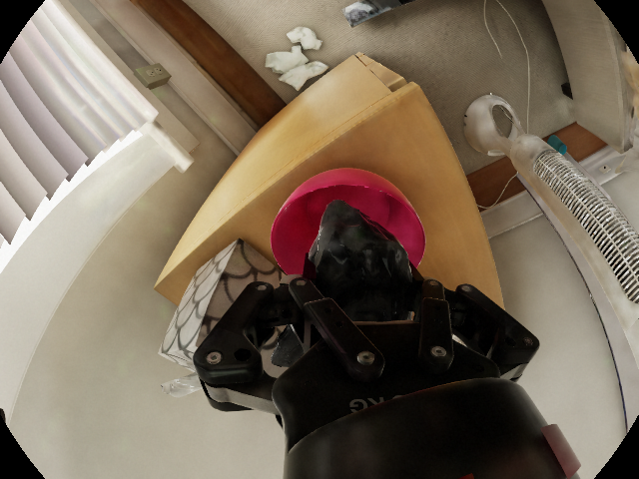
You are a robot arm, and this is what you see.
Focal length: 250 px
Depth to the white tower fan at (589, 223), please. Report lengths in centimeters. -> 30.4
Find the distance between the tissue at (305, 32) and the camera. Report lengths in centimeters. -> 63.0
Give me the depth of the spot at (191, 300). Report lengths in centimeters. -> 23.5
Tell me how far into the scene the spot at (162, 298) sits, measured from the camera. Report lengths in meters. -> 0.424
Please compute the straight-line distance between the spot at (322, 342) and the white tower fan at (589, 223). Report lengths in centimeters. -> 60.8
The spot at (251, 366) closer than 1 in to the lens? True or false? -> false
